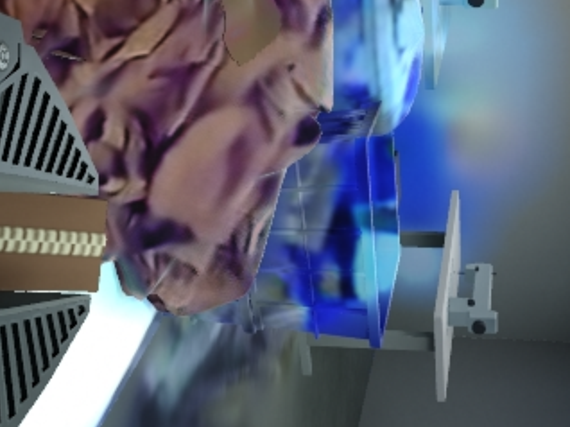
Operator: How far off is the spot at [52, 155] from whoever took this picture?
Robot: about 19.0 centimeters
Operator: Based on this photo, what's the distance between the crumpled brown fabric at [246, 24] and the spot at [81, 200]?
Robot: about 56.3 centimeters
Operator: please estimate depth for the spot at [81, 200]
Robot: about 23.2 centimeters
